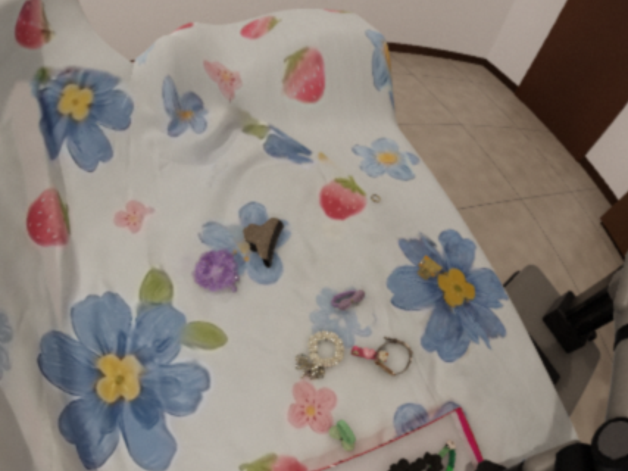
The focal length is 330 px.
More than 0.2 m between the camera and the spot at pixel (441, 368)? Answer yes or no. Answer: Yes
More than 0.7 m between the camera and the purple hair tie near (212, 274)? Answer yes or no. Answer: No
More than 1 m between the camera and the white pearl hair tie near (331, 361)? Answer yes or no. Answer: No
